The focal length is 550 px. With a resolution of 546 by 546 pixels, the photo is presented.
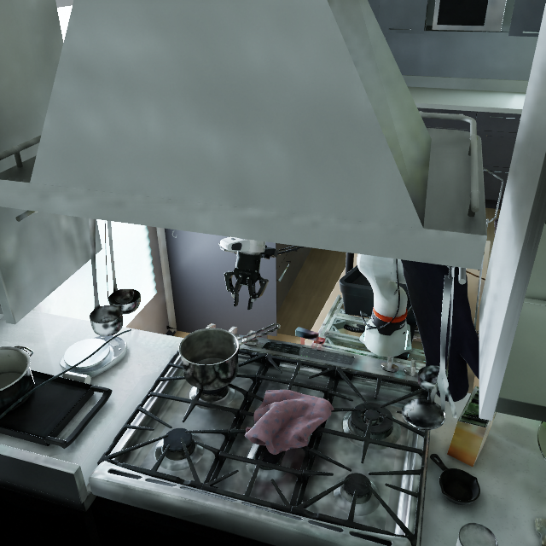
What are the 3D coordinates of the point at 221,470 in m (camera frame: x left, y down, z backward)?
(0.133, 0.507, -1.410)

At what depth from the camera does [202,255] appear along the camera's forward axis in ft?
10.044

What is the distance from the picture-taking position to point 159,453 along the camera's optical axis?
4.757 feet

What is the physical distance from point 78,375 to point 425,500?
1.028 metres

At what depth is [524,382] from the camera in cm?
83.4

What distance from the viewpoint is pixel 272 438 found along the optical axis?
139.0cm

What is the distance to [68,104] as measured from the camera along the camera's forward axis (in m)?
0.778

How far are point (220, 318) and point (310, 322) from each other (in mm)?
593

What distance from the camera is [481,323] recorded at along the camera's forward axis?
101.3 centimetres

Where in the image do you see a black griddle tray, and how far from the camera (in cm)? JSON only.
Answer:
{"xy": [47, 415], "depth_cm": 152.3}

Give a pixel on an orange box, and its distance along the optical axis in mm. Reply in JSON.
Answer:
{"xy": [472, 437], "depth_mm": 1337}

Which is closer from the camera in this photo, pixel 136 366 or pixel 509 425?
pixel 509 425

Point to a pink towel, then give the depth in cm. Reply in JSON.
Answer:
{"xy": [296, 423], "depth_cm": 143.5}

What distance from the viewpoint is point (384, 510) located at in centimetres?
130.4

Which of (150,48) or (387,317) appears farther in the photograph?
(387,317)

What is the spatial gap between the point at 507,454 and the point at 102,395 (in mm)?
1108

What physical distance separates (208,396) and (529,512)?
87.2 centimetres

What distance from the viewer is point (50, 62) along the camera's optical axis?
1064 millimetres

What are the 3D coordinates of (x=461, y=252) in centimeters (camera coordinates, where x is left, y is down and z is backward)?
(-24.5, -2.6, -71.3)

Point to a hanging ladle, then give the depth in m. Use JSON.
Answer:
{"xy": [111, 316], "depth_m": 1.276}

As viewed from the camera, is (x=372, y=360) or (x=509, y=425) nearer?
(x=509, y=425)
